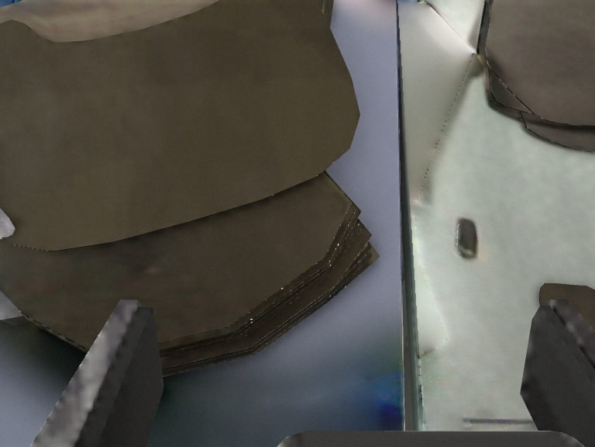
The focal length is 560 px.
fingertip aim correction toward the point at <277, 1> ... Left 2.6 centimeters, then up 3.7 centimeters.
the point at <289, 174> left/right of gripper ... Left.
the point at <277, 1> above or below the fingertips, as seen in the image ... Above.
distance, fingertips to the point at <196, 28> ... 39.2 centimeters.
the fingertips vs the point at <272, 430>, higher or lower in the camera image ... Higher.
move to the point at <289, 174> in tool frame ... Left 1.6 centimeters, then down 7.1 centimeters, then forward 28.5 centimeters.
